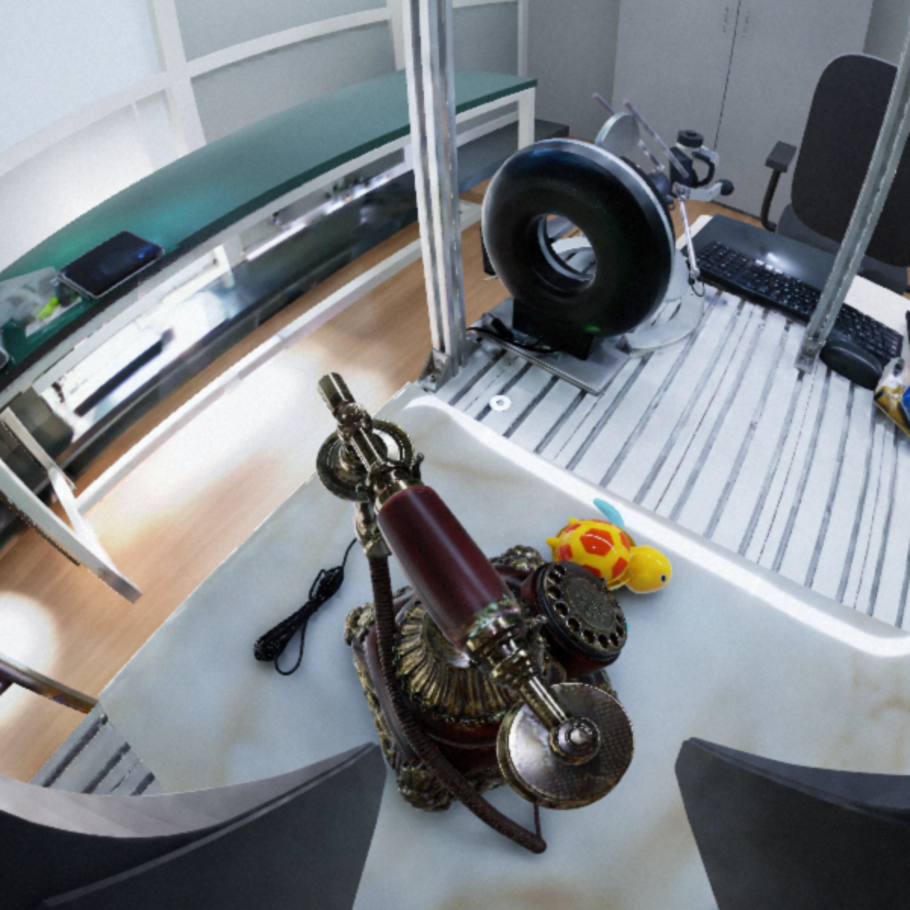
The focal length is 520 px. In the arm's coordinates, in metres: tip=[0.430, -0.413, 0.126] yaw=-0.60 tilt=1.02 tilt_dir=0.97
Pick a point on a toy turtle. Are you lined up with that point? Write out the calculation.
Toy turtle: pixel (613, 560)
Going straight down, the gripper lands at: (523, 773)
Error right in the picture: about 0.081 m
Error up in the picture: about 0.178 m
Picture right, in the arm's axes = (cos(yaw), sin(yaw)) = (cos(-0.60), sin(-0.60)) = (0.825, -0.565)
Picture up, in the arm's axes = (-sin(yaw), cos(yaw)) = (0.565, 0.825)
Move = error right * picture right + error up * picture up = 0.081 * (0.825, -0.565) + 0.178 * (0.565, 0.825) = (0.167, 0.101) m
Target = tip + move = (0.430, -0.413) + (0.167, 0.101) = (0.597, -0.312) m
Length of the move = sqrt(0.167^2 + 0.101^2) = 0.195 m
Lined up (within 0.02 m)? 0.195 >= 0.02, so no
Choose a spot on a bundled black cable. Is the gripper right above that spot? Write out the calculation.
Bundled black cable: pixel (274, 642)
Going straight down, the gripper lands at: (523, 773)
Error right in the picture: about -0.210 m
Error up in the picture: about 0.100 m
Picture right, in the arm's axes = (cos(yaw), sin(yaw)) = (cos(-0.60), sin(-0.60)) = (0.825, -0.565)
Picture up, in the arm's axes = (-sin(yaw), cos(yaw)) = (0.565, 0.825)
Move = error right * picture right + error up * picture up = -0.210 * (0.825, -0.565) + 0.100 * (0.565, 0.825) = (-0.117, 0.201) m
Target = tip + move = (0.430, -0.413) + (-0.117, 0.201) = (0.313, -0.212) m
Length of the move = sqrt((-0.117)^2 + 0.201^2) = 0.233 m
Lined up (within 0.02 m)? 0.233 >= 0.02, so no
